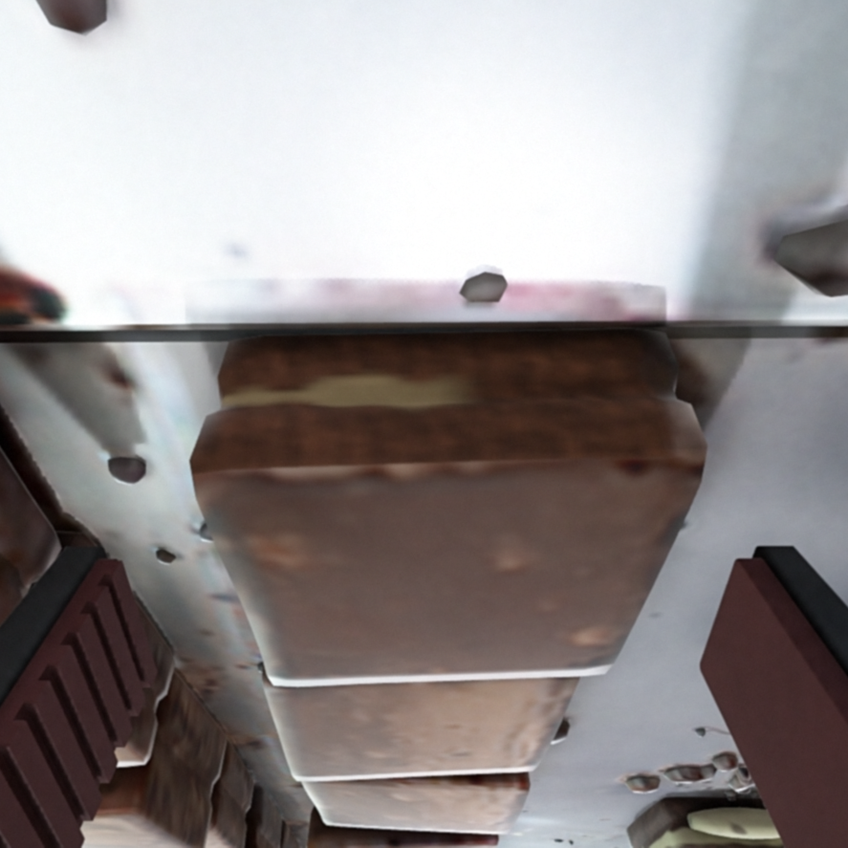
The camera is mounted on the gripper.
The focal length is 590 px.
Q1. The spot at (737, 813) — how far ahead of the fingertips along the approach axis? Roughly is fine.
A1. 6 cm

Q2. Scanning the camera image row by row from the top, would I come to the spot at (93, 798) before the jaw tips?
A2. no

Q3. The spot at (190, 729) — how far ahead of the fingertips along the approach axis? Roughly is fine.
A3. 3 cm

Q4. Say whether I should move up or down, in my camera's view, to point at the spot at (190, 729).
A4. down

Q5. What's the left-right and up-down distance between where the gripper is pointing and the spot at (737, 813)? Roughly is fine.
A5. right 12 cm, down 19 cm

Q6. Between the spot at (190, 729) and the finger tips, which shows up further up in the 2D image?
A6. the finger tips

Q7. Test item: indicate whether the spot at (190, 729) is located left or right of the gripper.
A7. left

